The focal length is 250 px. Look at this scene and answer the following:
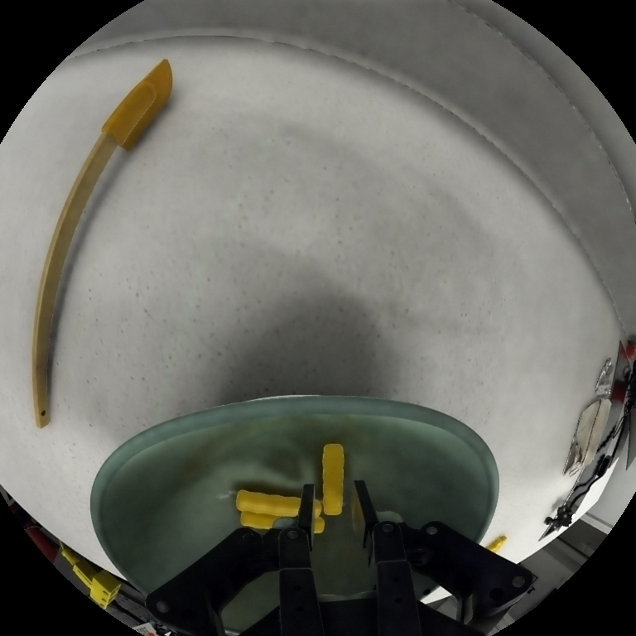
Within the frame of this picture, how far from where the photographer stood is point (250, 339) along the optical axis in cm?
13.4

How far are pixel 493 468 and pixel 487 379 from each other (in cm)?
12.5

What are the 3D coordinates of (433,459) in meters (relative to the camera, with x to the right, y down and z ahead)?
(0.053, 0.065, 0.094)

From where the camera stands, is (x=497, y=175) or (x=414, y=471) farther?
(x=497, y=175)

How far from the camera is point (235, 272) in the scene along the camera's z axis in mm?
131

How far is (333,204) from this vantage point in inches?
5.49

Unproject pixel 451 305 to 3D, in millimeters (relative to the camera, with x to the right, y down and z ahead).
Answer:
(92, -8, 155)

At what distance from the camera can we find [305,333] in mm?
139

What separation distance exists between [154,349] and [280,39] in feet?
0.933

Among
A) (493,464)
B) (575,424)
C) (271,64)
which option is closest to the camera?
(493,464)

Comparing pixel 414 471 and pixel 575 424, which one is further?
pixel 575 424

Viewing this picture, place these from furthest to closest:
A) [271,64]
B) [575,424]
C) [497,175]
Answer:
[575,424]
[497,175]
[271,64]

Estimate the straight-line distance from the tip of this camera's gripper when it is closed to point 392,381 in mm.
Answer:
78

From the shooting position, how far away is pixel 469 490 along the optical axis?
7.7cm

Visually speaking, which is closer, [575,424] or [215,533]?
[215,533]

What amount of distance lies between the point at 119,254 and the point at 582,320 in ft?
1.602

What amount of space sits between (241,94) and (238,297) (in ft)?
0.507

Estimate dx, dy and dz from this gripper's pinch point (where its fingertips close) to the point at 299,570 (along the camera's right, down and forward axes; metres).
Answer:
(-0.015, -0.016, -0.067)

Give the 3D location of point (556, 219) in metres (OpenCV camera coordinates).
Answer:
(0.286, -0.119, 0.185)

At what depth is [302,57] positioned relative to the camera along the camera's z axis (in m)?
0.132

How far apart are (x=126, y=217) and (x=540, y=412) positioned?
0.410m

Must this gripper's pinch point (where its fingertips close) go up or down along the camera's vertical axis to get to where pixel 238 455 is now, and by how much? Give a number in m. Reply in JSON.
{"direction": "up", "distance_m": 0.023}

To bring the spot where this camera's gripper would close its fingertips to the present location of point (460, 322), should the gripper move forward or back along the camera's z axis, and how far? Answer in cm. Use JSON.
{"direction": "forward", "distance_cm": 3.6}

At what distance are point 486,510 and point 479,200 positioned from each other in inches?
8.31

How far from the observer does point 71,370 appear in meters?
0.111

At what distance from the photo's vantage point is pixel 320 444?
13.3cm

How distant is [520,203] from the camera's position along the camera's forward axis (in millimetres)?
170
